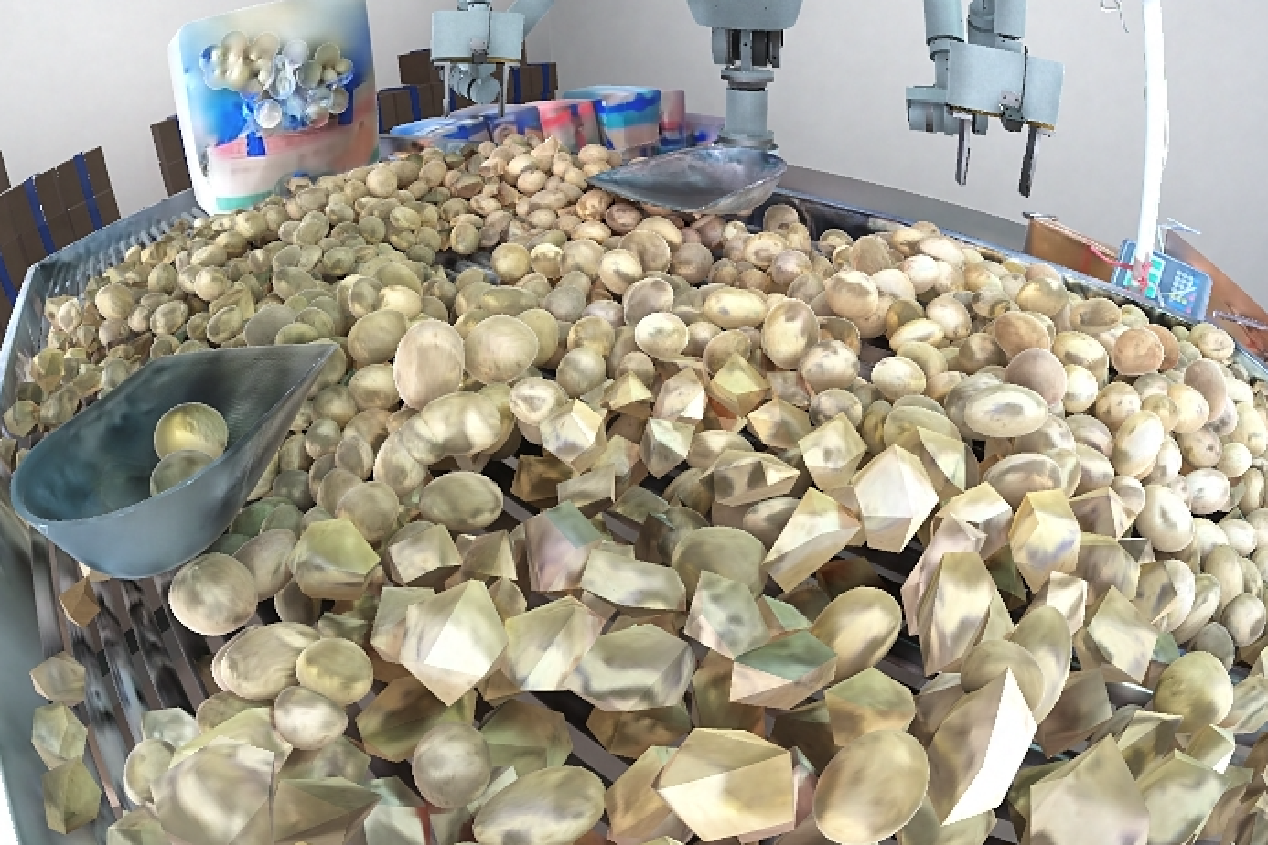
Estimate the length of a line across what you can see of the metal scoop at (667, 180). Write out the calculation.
Actual size: about 24.2 cm
Edges: (583, 180), (779, 180)
Apparent size = 779 - 583 = 196 px
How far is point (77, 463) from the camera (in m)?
0.229
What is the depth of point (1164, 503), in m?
0.229
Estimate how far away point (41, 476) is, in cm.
19.2
